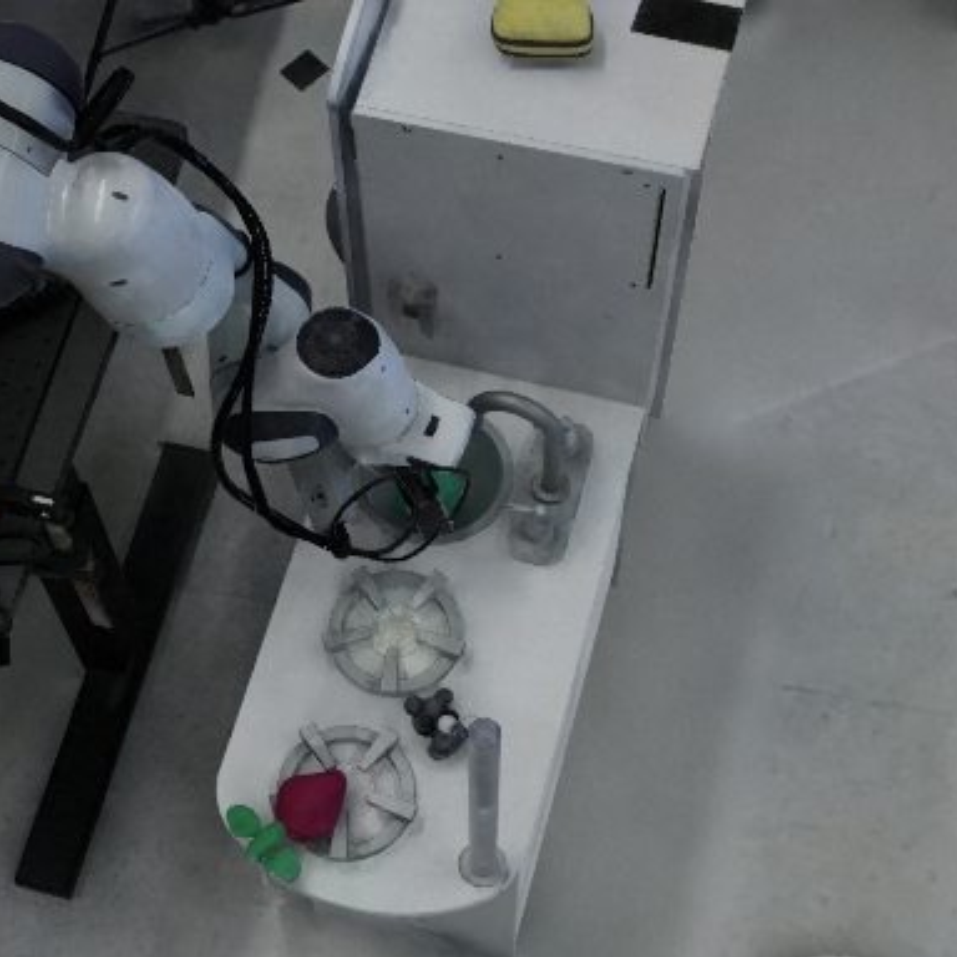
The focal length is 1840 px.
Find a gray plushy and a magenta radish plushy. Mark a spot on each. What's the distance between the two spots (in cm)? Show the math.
Gray plushy: at (442, 731), depth: about 172.0 cm
Magenta radish plushy: at (295, 813), depth: about 167.6 cm
Offset across the image: about 15.4 cm
Depth offset = 172.0 - 167.6 = 4.4 cm
Distance = sqrt(offset across the image^2 + depth offset^2) = sqrt(15.4^2 + 4.4^2) = 16.0 cm
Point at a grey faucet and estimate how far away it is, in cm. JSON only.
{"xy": [534, 409], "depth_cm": 171.4}
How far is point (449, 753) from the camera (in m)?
1.735
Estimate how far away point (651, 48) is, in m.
1.603
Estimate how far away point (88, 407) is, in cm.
164.8
